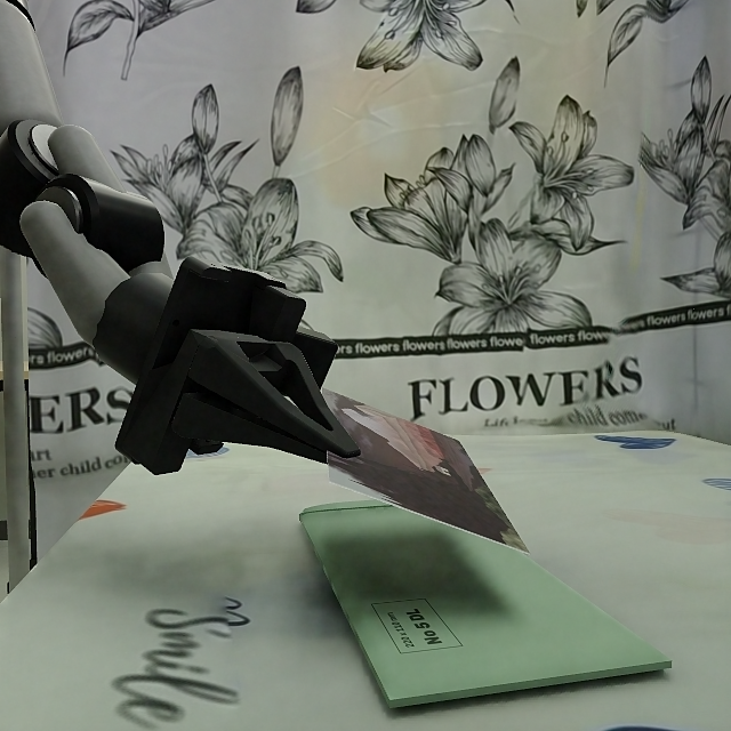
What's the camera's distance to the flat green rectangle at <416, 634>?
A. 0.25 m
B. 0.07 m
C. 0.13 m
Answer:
A
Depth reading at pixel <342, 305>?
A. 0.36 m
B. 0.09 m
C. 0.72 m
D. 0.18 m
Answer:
C
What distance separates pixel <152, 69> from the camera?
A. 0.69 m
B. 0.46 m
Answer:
A
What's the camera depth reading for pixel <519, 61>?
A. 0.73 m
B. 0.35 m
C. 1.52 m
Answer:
A
